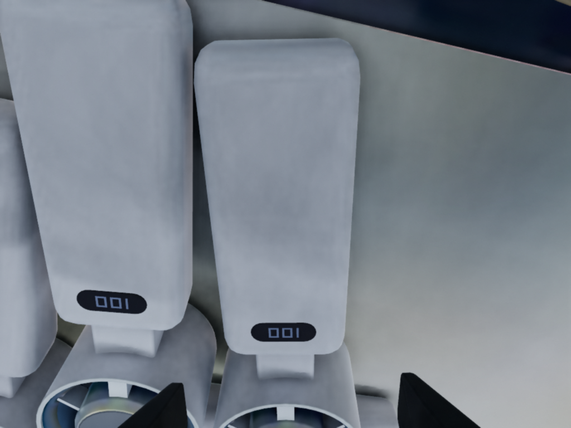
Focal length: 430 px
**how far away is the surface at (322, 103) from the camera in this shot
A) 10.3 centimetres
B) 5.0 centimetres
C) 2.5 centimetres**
A

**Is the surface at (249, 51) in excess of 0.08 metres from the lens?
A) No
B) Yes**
B

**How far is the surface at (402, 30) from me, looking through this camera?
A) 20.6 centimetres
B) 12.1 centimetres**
B

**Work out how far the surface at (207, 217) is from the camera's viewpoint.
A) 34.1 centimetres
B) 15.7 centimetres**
B

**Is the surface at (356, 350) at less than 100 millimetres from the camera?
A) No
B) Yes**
A

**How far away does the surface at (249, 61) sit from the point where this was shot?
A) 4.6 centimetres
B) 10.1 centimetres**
B

